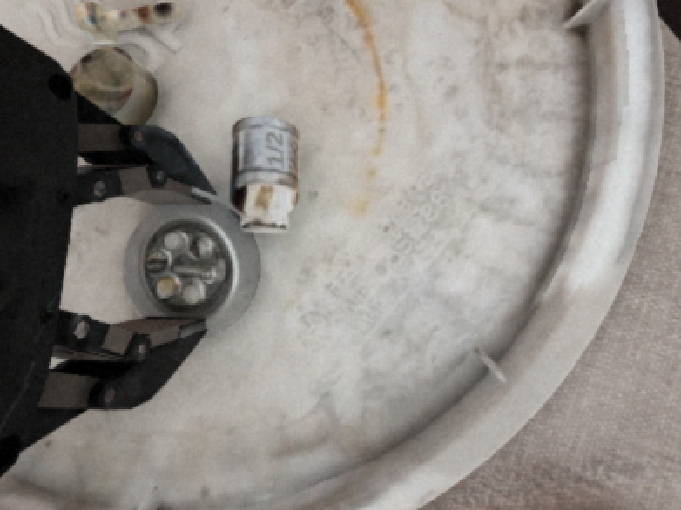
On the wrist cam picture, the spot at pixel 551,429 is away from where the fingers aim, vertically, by 7.2 centimeters down.
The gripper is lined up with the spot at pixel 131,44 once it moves 4.6 centimeters to the left and 12.0 centimeters up.
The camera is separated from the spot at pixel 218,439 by 15.1 centimeters.
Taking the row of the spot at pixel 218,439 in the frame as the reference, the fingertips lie above it.
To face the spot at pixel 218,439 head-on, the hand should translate 1.8 centimeters to the right and 8.1 centimeters down.
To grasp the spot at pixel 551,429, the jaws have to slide right.
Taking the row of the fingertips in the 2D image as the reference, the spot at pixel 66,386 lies below it.
